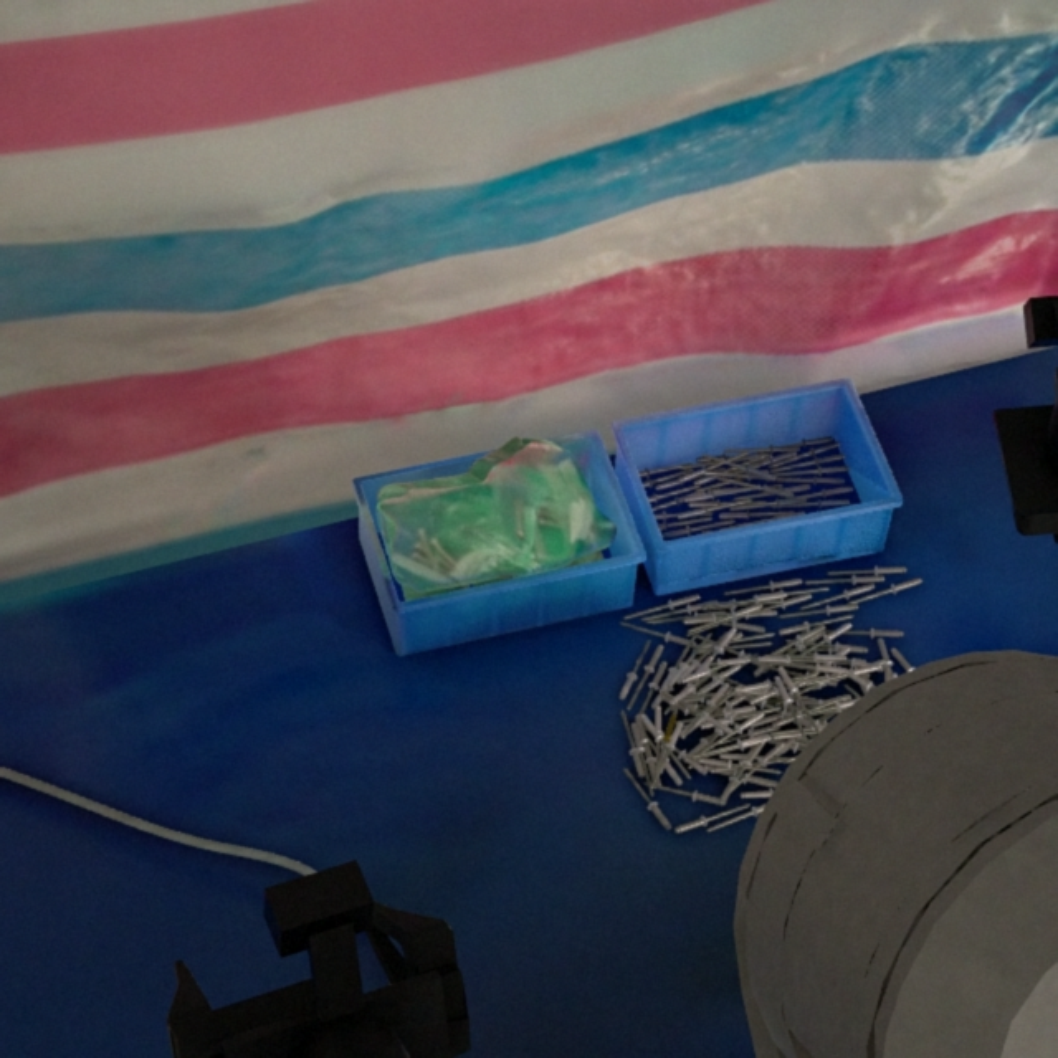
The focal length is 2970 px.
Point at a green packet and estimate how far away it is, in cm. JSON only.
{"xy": [437, 544], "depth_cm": 164.4}
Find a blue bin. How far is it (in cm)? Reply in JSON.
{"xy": [817, 409], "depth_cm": 174.5}
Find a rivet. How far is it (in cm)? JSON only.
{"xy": [752, 723], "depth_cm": 163.6}
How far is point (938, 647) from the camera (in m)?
1.685
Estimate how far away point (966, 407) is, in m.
1.793
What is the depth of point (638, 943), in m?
1.562
